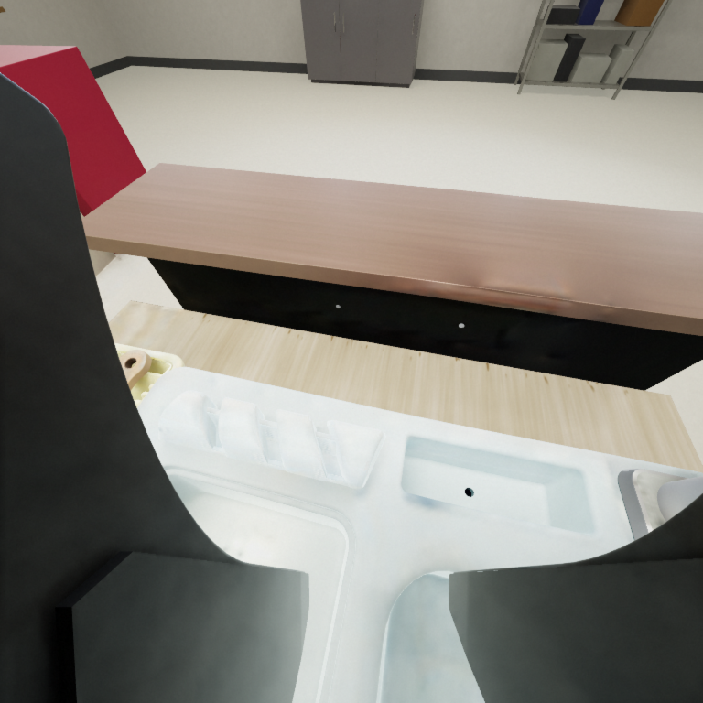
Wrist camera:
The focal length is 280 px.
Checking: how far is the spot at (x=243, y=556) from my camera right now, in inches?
roughly 6.9 inches
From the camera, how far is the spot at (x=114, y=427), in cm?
roughly 2.1 centimetres
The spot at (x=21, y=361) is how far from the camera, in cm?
roughly 1.5 centimetres
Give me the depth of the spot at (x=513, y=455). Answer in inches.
roughly 6.2 inches
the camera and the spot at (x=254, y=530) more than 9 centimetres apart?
yes
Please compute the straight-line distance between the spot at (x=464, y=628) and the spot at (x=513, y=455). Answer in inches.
roughly 4.0 inches
